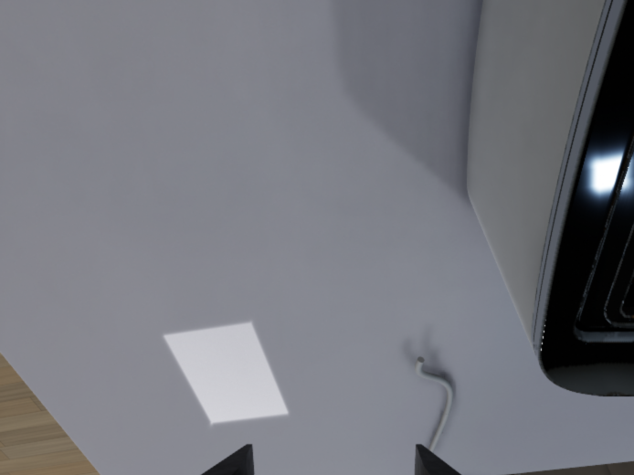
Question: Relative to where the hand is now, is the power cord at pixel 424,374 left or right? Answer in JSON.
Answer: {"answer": "right"}

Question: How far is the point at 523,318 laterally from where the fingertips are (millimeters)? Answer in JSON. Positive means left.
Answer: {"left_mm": -93}

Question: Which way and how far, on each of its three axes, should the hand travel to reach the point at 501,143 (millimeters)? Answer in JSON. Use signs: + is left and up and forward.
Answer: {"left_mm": -86, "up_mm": 65, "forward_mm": 169}

